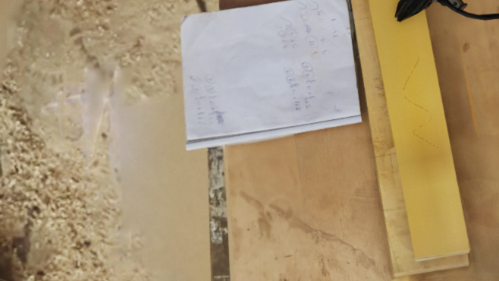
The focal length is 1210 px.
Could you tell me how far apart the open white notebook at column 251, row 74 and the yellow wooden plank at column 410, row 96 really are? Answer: About 0.22 m
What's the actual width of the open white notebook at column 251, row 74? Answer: About 0.23 m
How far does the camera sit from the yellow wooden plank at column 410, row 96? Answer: About 1.54 m
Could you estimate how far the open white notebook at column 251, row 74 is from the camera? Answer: About 1.64 m
